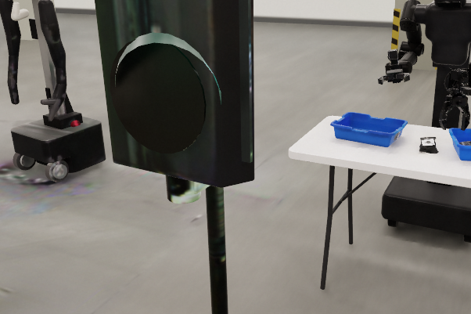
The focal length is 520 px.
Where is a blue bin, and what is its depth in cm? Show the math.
Pixel: (345, 129)
Edges: (330, 123), (401, 134)
Apparent size = sqrt((401 - 330)^2 + (134 - 123)^2) = 72 px
Physical size: about 34.4 cm
Depth = focal length * physical size / apparent size = 520 * 34.4 / 72 = 248.4 cm
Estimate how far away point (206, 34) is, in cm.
96.7
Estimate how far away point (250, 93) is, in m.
1.019
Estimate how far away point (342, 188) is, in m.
3.786
